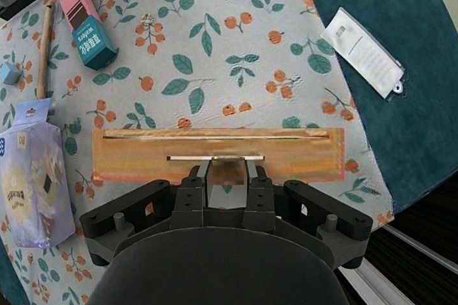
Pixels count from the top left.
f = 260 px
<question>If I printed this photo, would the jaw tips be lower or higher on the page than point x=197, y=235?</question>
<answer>In the photo, the jaw tips appear higher than point x=197, y=235.</answer>
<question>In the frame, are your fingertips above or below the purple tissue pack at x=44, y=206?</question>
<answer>In the frame, the fingertips are above the purple tissue pack at x=44, y=206.</answer>
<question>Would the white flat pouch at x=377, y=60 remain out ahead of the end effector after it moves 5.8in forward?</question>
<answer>Yes.</answer>
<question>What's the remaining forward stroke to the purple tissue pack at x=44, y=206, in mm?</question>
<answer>Around 126mm to go.</answer>
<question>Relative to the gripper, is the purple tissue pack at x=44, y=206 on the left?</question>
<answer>Yes.</answer>
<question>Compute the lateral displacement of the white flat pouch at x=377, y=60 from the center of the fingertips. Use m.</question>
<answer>Just about 0.273m right.</answer>
